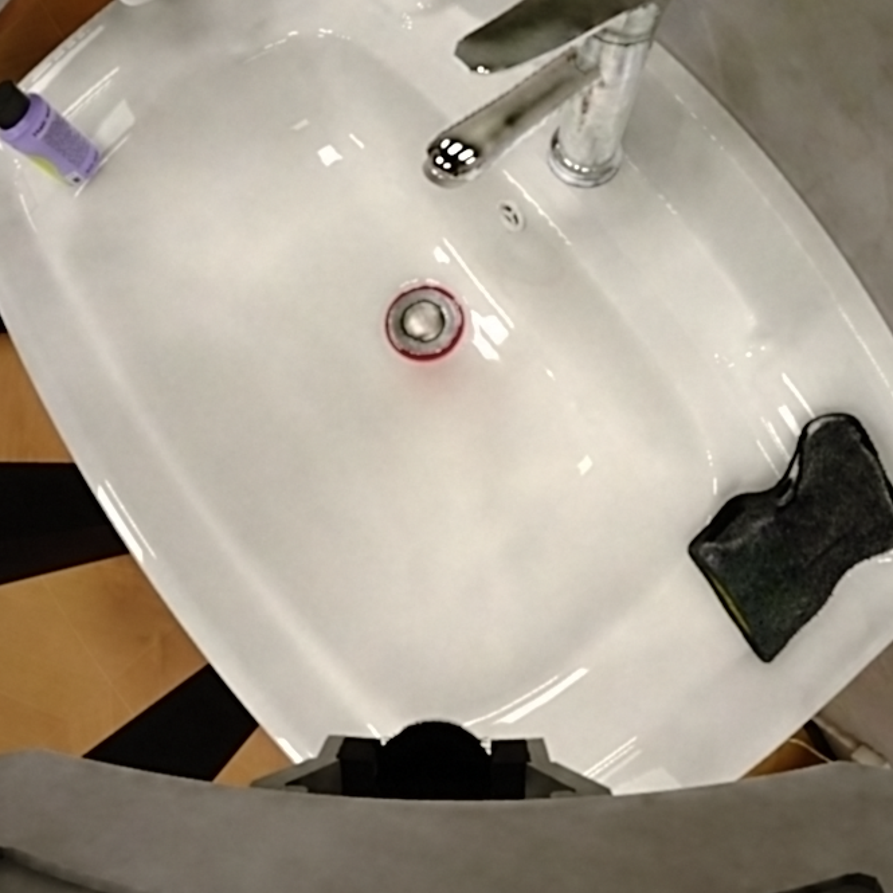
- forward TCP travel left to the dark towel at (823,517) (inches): 7
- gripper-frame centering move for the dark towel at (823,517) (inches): 9 right, 2 up
